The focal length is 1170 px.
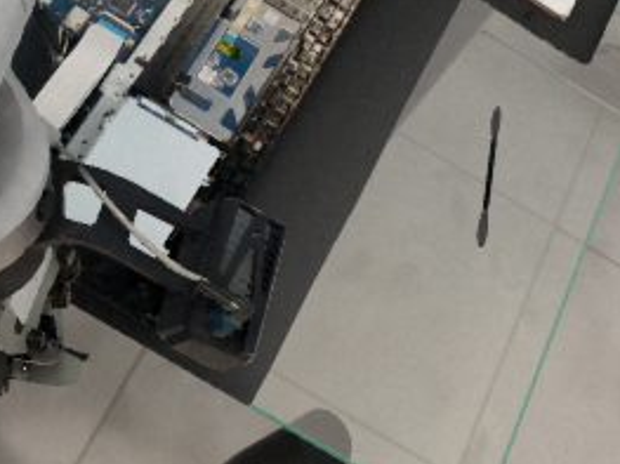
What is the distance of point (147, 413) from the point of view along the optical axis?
1.498 m

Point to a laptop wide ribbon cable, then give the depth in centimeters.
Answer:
(57,88), 76.8 centimeters

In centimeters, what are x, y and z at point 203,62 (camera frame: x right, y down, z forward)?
(-7.5, -12.0, 82.4)

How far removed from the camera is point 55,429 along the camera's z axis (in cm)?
145.2

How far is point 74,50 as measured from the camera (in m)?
0.783

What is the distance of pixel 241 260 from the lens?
49.2cm

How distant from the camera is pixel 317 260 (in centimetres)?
80.0

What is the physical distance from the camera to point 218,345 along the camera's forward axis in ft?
1.566

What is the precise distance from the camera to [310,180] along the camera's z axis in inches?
32.43

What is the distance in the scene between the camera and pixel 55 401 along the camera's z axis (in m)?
1.466
